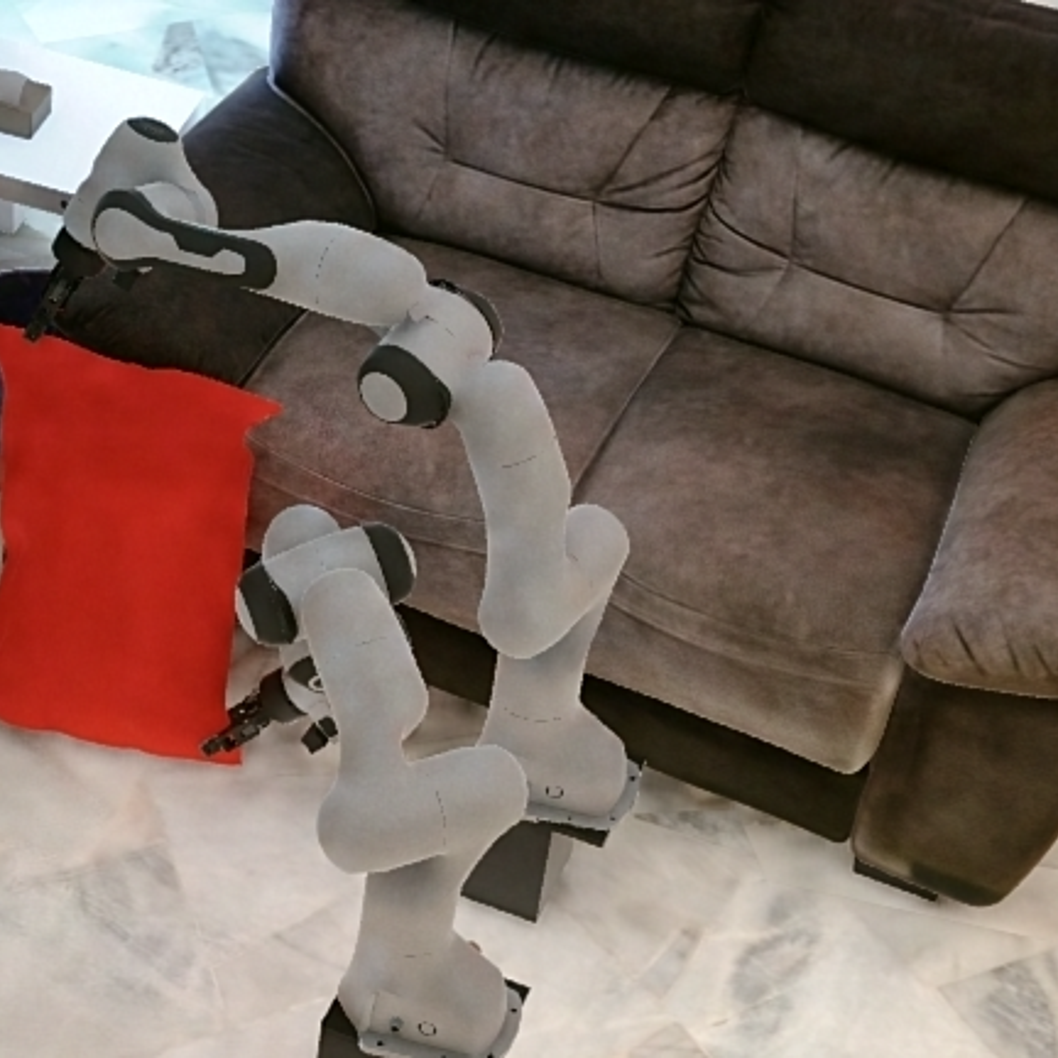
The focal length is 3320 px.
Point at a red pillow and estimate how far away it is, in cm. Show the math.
Location: (135, 655)
Opposite edges: (93, 741), (135, 365)
Span in the image = √((135 − 93)² + (741 − 365)²) = 378 px
Physical span ≈ 53.6 cm
Distance = focal length × physical span / span in the image = 3320 × 53.6 / 378 = 470.8 cm
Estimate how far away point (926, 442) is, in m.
4.546
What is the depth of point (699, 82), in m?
4.627
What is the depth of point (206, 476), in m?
4.362
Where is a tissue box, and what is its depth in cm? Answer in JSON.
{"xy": [8, 99], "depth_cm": 501.6}
